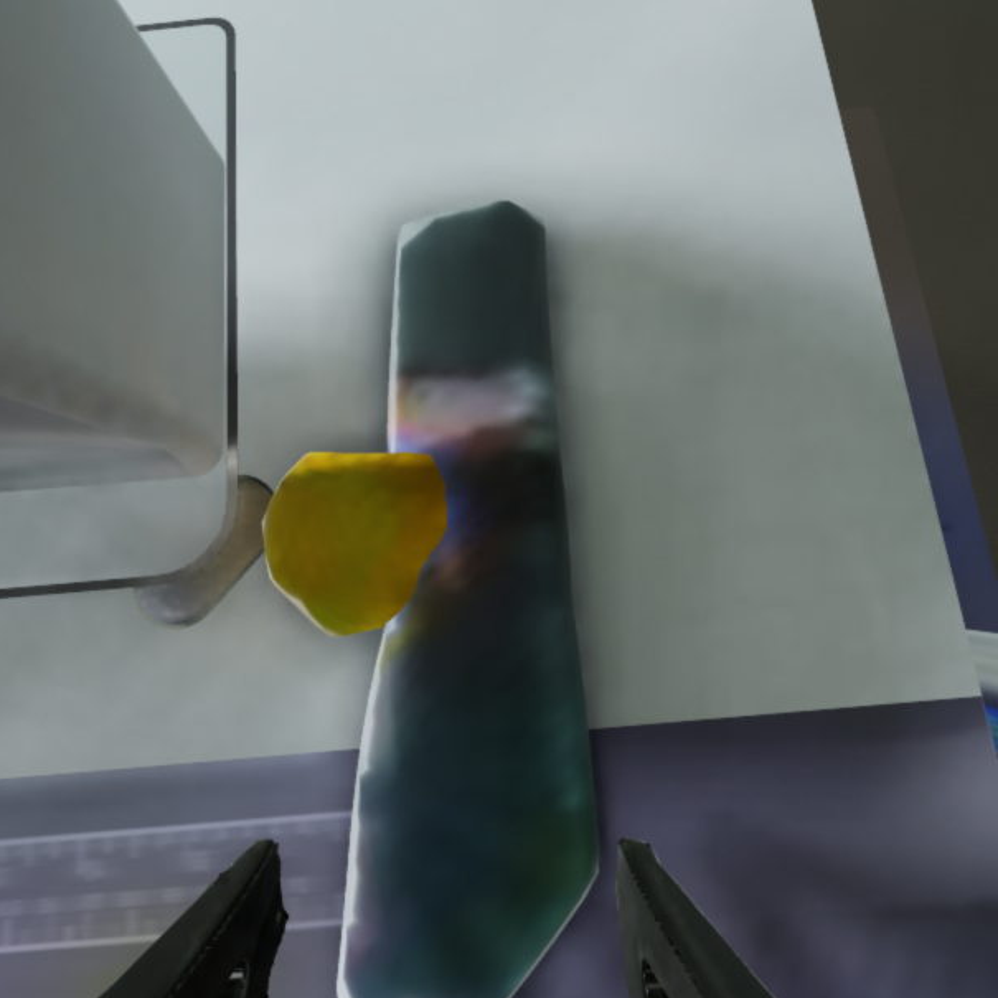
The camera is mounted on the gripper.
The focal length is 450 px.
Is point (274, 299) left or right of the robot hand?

left

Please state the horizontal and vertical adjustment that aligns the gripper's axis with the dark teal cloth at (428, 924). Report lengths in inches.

0.2in to the left, 1.2in down

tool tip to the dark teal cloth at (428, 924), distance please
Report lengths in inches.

1.4in

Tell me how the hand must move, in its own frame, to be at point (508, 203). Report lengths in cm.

1.4cm to the right, 12.9cm up, 6.7cm forward

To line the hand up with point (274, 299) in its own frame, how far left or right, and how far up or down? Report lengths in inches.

2.1in to the left, 4.2in up

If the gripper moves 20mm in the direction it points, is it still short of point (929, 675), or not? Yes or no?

yes

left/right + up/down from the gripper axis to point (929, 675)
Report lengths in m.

0.117m to the right, 0.013m up

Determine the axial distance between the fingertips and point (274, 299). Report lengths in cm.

7.8cm

